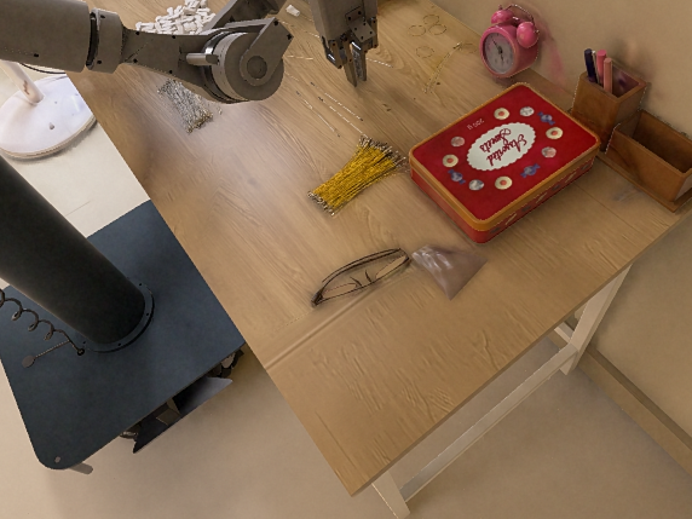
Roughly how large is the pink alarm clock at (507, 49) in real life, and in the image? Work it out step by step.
Actual span ≈ 10.9 cm
Endpoints: (494, 76), (527, 11)
Span in pixels = √((527 - 494)² + (76 - 11)²) = 73 px
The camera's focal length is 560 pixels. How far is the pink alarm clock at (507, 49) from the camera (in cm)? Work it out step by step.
Distance = focal length × actual span / span in pixels = 560 × 10.9 / 73 = 83.6 cm
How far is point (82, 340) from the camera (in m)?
1.296
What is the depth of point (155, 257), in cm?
141.2
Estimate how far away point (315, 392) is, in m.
0.673
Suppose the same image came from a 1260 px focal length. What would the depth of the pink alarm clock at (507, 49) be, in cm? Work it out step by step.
Distance = focal length × actual span / span in pixels = 1260 × 10.9 / 73 = 188.1 cm
